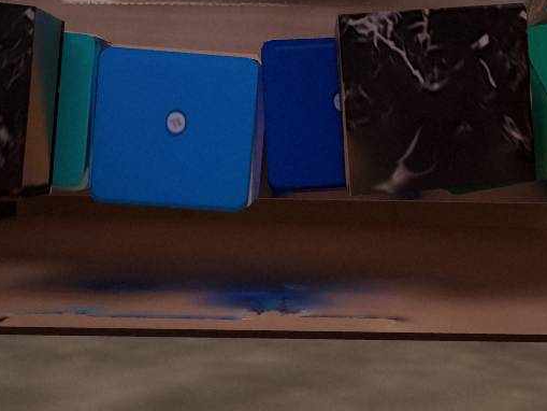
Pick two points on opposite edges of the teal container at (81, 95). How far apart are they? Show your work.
Real span ≈ 11.9 cm
Edge pixels: (76, 190), (88, 33)
Span in pixels = √((88 - 76)² + (190 - 33)²) = 157 px
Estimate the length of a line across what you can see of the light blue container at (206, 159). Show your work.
Real span ≈ 13.4 cm
Edge pixels: (94, 122), (263, 134)
Span in pixels = √((263 - 94)² + (134 - 122)²) = 169 px
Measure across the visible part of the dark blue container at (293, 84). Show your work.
Real span ≈ 11.8 cm
Edge pixels: (299, 38), (307, 192)
Span in pixels = √((307 - 299)² + (192 - 38)²) = 154 px
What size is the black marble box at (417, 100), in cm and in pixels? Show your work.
Real span ≈ 13.5 cm
Edge pixels: (339, 105), (530, 93)
Span in pixels = √((530 - 339)² + (105 - 93)²) = 191 px
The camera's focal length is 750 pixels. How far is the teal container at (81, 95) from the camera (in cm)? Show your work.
Depth = focal length · real span / span in pixels = 750 · 11.9 / 157 = 56.8 cm
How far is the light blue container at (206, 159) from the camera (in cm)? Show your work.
Depth = focal length · real span / span in pixels = 750 · 13.4 / 169 = 59.5 cm
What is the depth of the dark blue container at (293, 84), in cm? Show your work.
Depth = focal length · real span / span in pixels = 750 · 11.8 / 154 = 57.5 cm
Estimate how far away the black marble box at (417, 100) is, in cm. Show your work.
Depth = focal length · real span / span in pixels = 750 · 13.5 / 191 = 53.0 cm
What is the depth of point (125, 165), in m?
0.57
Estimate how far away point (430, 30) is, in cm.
51.7
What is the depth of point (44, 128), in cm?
53.8
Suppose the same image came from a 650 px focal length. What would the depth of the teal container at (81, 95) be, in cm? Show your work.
Depth = focal length · real span / span in pixels = 650 · 11.9 / 157 = 49.3 cm
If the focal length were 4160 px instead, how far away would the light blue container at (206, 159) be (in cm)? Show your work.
Depth = focal length · real span / span in pixels = 4160 · 13.4 / 169 = 329.8 cm
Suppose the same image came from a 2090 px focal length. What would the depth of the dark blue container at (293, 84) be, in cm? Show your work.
Depth = focal length · real span / span in pixels = 2090 · 11.8 / 154 = 160.1 cm
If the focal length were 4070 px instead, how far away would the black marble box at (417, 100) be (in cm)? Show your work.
Depth = focal length · real span / span in pixels = 4070 · 13.5 / 191 = 287.7 cm
